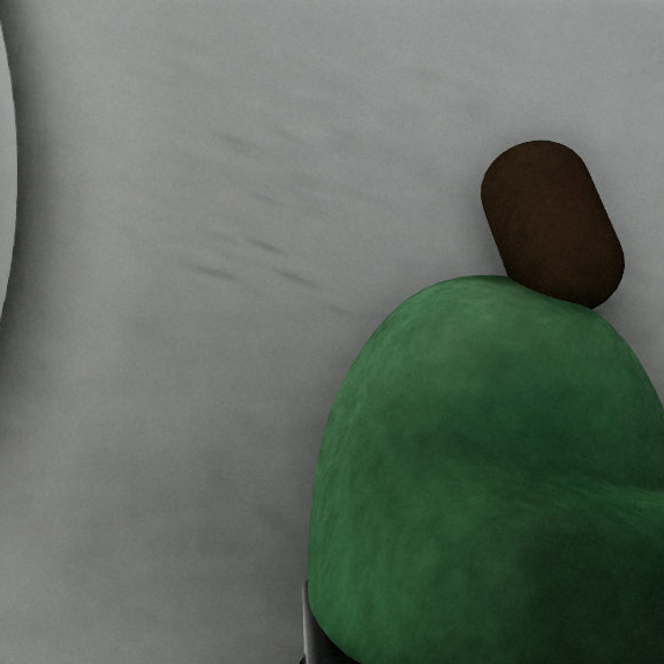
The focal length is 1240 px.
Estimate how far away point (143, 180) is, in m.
0.190
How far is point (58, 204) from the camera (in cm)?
19.1
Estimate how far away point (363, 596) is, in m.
0.138
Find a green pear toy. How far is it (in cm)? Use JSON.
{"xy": [487, 506], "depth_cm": 13.6}
